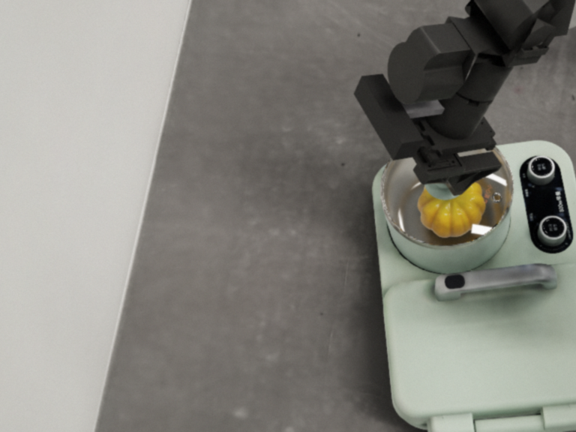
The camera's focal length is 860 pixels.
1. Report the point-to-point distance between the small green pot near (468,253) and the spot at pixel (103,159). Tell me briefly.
About 48.9 cm, straight-line.
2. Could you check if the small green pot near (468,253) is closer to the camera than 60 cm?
no
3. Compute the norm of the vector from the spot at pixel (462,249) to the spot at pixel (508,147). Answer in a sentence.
They're about 20.0 cm apart.
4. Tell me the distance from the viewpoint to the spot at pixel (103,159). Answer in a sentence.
I'd estimate 113.8 cm.
